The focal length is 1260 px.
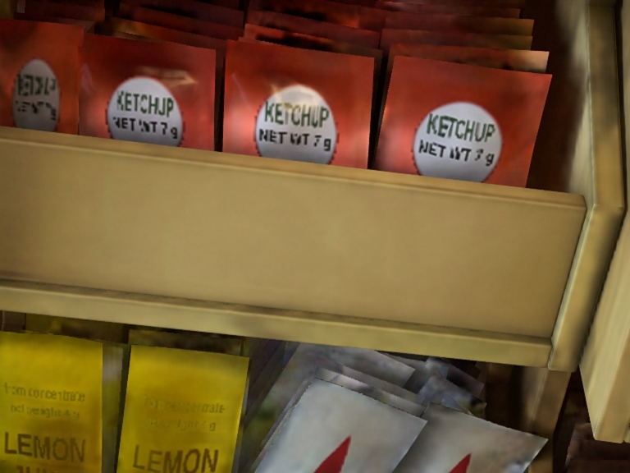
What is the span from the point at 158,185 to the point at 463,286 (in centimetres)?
8.1

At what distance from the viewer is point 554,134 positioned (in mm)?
353

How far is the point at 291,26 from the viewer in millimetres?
334

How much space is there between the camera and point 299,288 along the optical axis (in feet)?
1.044

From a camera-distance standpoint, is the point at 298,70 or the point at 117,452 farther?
the point at 117,452

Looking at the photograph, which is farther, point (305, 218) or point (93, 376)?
point (93, 376)

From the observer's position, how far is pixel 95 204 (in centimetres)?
30.3

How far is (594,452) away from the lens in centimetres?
38.1

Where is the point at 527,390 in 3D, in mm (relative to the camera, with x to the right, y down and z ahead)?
(66, 48, 395)

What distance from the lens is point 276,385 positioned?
39.4cm

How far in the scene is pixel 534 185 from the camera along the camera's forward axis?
0.373 meters

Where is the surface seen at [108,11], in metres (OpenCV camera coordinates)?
(-0.057, -0.062, 0.350)

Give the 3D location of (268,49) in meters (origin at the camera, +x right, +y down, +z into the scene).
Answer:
(-0.011, -0.046, 0.310)

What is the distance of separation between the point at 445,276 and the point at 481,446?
7.9 cm

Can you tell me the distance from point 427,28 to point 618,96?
0.056 metres

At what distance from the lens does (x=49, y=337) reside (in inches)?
14.39

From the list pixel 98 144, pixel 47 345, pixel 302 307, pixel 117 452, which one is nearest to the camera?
pixel 98 144

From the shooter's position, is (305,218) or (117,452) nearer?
(305,218)

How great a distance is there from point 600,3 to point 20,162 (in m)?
0.155

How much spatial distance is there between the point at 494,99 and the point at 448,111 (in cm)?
1.2

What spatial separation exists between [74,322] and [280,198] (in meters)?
0.113

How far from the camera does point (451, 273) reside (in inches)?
12.43

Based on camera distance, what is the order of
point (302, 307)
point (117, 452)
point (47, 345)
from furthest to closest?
point (117, 452)
point (47, 345)
point (302, 307)
